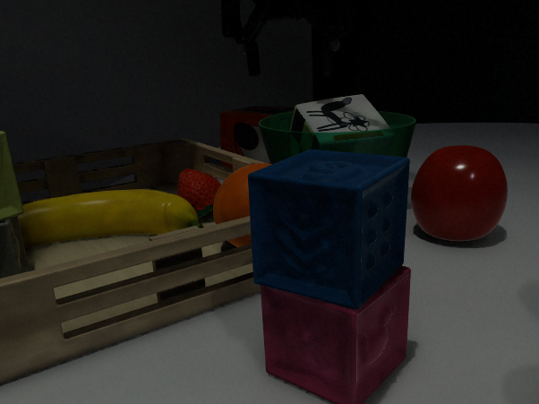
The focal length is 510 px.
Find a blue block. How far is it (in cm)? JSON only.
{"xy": [320, 253], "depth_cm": 21.5}
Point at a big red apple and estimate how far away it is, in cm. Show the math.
Position in the image: (469, 179)
Edges: (411, 193), (507, 193)
Span in pixels = 507 - 411 = 96 px
Actual span ≈ 7.4 cm
Depth = focal length × actual span / span in pixels = 510 × 7.4 / 96 = 39.3 cm
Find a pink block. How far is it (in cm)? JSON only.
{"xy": [346, 367], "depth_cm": 23.0}
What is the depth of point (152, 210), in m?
0.427
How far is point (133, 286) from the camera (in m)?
0.289
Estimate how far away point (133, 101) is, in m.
1.264
